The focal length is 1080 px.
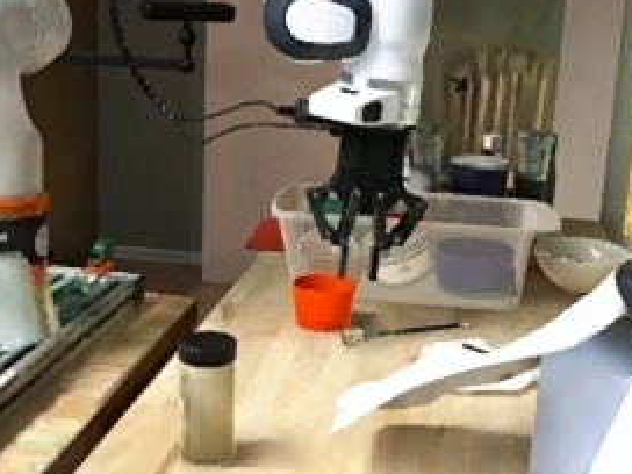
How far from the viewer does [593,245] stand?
4.940 ft

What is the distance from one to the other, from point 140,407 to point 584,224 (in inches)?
41.51

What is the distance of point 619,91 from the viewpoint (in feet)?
5.883

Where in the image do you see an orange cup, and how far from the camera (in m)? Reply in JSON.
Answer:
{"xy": [321, 298], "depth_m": 1.239}

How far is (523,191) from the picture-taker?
1548 mm

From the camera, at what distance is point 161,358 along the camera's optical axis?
4.510ft

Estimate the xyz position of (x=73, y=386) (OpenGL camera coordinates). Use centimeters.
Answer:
(-26.4, -16.4, -121.0)

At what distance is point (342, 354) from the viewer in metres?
1.189

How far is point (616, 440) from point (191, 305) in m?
1.055

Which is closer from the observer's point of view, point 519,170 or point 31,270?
point 31,270

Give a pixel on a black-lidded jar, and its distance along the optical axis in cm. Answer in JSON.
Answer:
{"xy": [217, 412], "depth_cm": 90.7}

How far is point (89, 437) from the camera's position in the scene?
1126 millimetres

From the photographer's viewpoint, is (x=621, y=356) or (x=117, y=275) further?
(x=117, y=275)

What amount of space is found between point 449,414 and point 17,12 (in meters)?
0.583

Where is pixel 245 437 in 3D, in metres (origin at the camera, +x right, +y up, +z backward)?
(-0.063, -0.180, -0.975)

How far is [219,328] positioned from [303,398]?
21.9cm

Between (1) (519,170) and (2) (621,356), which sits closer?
(2) (621,356)

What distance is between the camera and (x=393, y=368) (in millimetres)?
1154

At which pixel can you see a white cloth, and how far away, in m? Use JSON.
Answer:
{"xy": [361, 403], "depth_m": 0.900}

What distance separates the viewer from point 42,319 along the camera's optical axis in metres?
1.215
